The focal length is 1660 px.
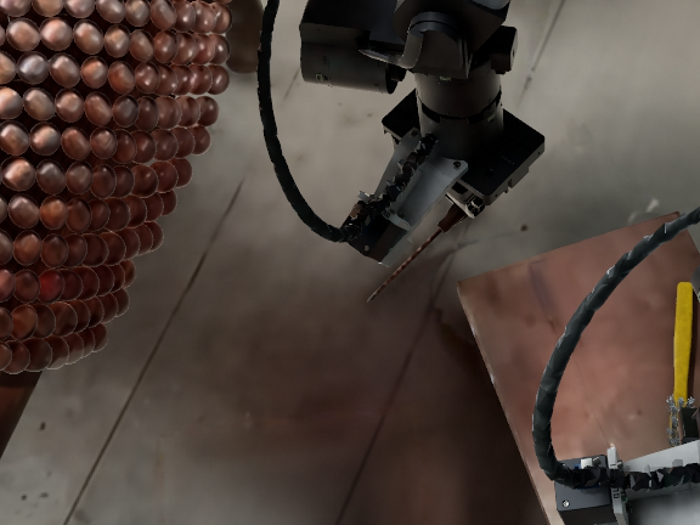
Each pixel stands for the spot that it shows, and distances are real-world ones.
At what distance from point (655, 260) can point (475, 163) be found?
138 millimetres

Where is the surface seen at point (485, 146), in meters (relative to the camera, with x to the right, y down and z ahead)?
(0.092, -0.079, 1.131)

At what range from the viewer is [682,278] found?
43.45 inches

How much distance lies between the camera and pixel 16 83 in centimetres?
84.7

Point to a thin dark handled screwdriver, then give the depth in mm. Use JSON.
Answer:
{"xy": [451, 214], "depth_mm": 1226}

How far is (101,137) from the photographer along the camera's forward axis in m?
0.861

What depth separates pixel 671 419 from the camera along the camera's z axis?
40.63 inches

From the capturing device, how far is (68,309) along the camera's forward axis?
0.860m

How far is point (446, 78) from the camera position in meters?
1.057

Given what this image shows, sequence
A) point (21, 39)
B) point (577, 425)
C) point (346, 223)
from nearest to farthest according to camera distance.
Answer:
point (21, 39)
point (577, 425)
point (346, 223)

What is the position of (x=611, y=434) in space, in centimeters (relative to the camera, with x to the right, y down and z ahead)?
(16.6, 10.9, 105.3)

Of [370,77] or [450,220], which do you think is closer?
[370,77]

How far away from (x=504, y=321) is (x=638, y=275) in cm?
9.5

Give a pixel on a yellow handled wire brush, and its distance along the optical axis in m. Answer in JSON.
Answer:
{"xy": [682, 351], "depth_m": 1.069}

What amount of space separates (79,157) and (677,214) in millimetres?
456

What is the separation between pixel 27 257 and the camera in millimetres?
819

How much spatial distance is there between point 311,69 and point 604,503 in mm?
369

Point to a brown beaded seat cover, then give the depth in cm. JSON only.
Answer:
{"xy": [82, 291], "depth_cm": 85.9}

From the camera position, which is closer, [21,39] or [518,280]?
[21,39]

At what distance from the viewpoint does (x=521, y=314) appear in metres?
1.102
